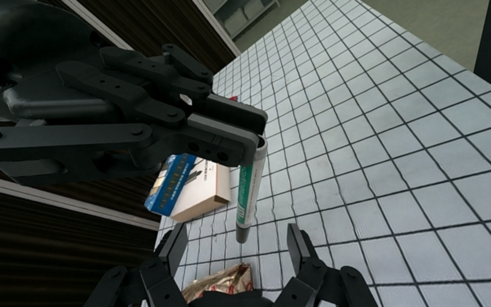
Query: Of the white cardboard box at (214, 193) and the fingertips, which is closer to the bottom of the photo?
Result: The fingertips.
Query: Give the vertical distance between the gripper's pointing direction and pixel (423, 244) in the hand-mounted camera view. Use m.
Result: Down 0.046 m.
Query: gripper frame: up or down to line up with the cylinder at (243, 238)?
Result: Down.
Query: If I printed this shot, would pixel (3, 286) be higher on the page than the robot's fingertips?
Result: No.
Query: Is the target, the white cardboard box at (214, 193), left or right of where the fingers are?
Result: Left.
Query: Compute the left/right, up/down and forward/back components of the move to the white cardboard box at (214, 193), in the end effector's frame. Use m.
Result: Left 0.058 m, down 0.082 m and forward 0.213 m.
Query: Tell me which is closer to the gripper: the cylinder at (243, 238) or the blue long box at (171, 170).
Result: The cylinder.
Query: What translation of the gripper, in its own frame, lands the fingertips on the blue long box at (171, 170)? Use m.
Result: Left 0.174 m, down 0.062 m and forward 0.296 m.
